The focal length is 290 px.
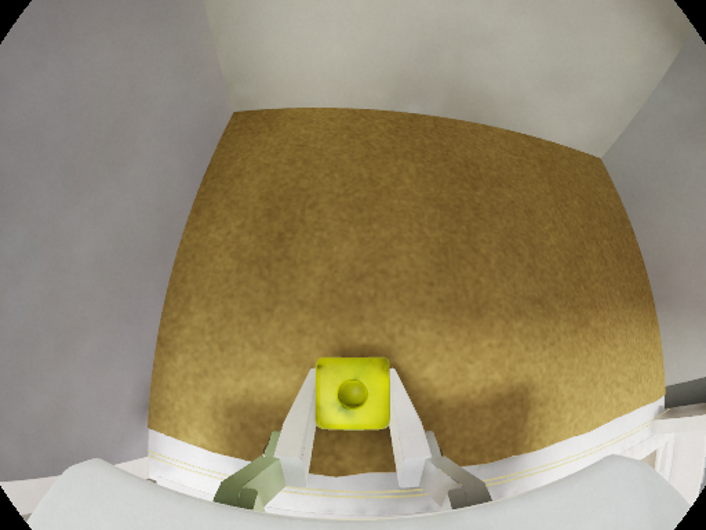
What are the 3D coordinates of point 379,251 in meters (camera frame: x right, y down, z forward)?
(0.019, -0.009, 0.200)

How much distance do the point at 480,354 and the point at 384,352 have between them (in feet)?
0.216

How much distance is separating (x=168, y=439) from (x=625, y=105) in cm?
53.6

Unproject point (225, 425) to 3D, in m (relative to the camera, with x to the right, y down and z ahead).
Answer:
(-0.080, 0.101, 0.149)

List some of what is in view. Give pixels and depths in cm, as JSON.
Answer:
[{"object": "yellow block", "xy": [363, 388], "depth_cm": 13.6}]

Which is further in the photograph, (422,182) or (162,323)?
(422,182)

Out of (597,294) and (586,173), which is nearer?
(597,294)

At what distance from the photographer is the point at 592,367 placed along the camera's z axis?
16.5cm

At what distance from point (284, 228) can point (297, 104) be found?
0.495 ft

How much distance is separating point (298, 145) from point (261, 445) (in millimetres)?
239

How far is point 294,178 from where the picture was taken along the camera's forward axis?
0.740 ft

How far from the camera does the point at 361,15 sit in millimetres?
172

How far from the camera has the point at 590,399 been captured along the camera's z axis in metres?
0.154

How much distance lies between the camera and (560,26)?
0.141 meters

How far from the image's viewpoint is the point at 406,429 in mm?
101

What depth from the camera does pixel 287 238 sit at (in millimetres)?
203

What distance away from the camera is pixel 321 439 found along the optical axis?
0.149 m

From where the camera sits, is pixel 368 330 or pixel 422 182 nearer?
pixel 368 330
